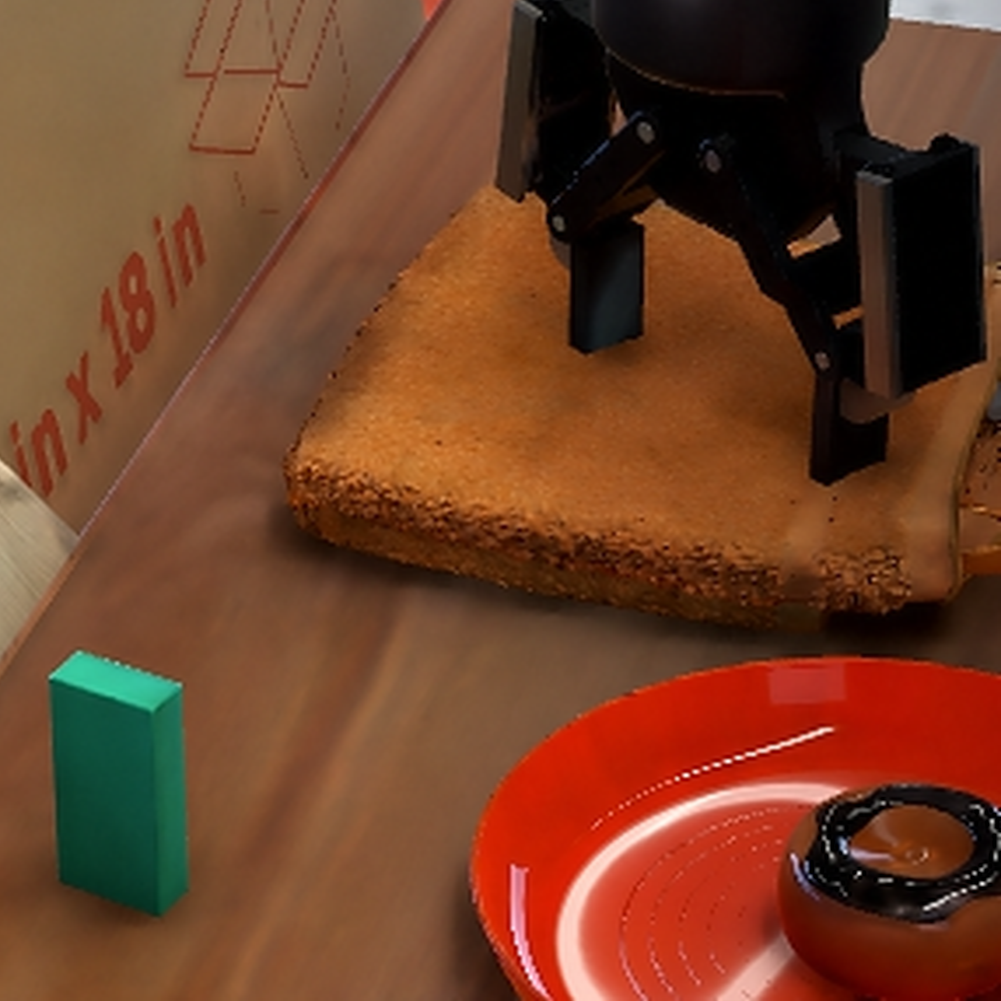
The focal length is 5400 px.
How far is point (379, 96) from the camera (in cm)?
165.6
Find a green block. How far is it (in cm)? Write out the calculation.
Pixel: (103, 778)
Edges: (53, 787), (185, 780)
Apparent span = sqrt((185 - 53)^2 + (787 - 780)^2) = 132 px
Physical span: about 3.2 cm
Distance from the camera = focal length * physical span / apparent span = 5400 * 3.2 / 132 = 130.9 cm
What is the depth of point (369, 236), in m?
1.576
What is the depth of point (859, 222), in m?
1.336
